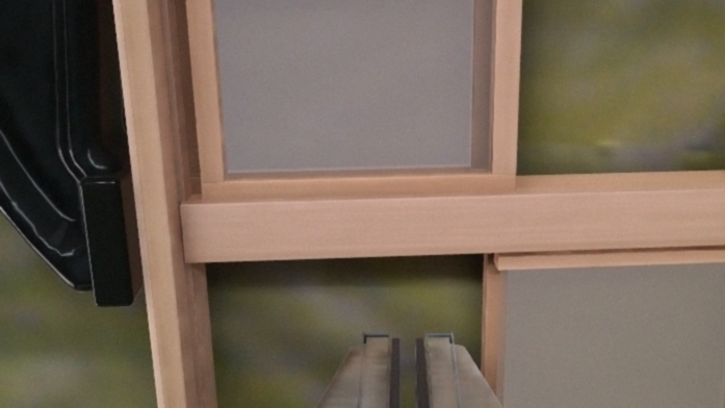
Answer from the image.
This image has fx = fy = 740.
Operator: tool tip to pixel <8, 334>, distance please
(Unit: inches) Roughly is fine.
Robot: 4 inches
Operator: Pixel <633, 246> — depth? (Unit: inches) Roughly is fine.
Robot: 6 inches
Operator: To center the gripper on pixel <633, 246>, go left or right?
Robot: right
Operator: For the tool to point directly at pixel <633, 246>, does it move up or down in the camera picture?
Robot: up
